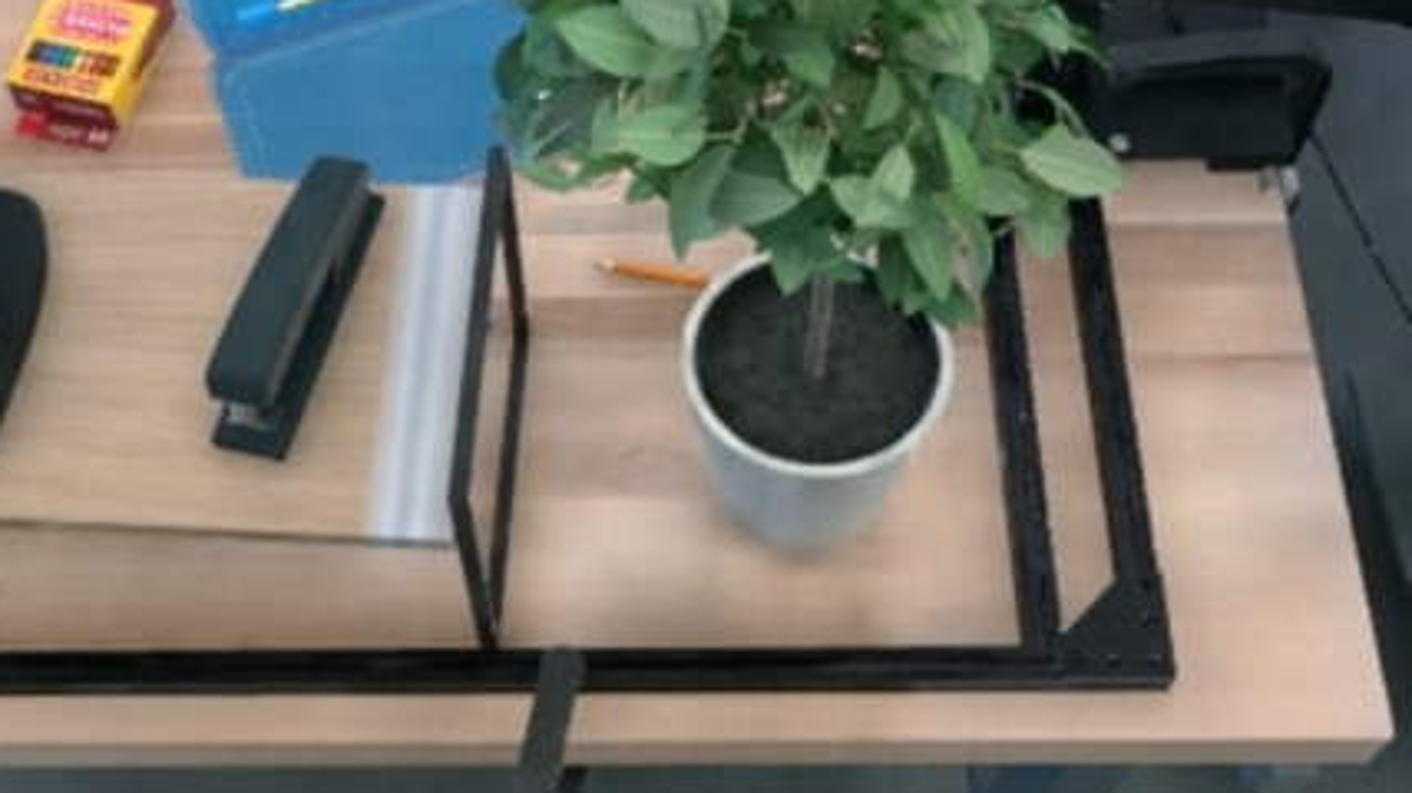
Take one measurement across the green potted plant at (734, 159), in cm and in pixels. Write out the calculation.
Physical size ≈ 21.1 cm
Edges: (532, 184), (1077, 118)
Size in the image = √((1077 - 532)² + (184 - 118)²) = 549 px
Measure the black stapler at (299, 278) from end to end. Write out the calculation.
Physical size ≈ 15.7 cm
Edges: (231, 452), (346, 158)
Size in the image = √((346 - 231)² + (452 - 158)²) = 316 px
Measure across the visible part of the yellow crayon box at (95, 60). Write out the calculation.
Physical size ≈ 7.5 cm
Edges: (33, 29), (141, 84)
Size in the image = √((141 - 33)² + (84 - 29)²) = 121 px
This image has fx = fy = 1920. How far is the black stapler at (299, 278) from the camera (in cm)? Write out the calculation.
Depth = focal length × physical size / size in the image = 1920 × 15.7 / 316 = 95.4 cm
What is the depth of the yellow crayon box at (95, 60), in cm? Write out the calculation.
Depth = focal length × physical size / size in the image = 1920 × 7.5 / 121 = 119.0 cm
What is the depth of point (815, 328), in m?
0.910
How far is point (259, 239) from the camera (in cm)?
97.3
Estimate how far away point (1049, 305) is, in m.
1.105
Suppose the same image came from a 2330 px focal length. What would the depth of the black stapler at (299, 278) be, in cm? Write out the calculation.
Depth = focal length × physical size / size in the image = 2330 × 15.7 / 316 = 115.8 cm
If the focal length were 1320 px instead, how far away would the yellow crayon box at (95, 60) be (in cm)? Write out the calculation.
Depth = focal length × physical size / size in the image = 1320 × 7.5 / 121 = 81.8 cm
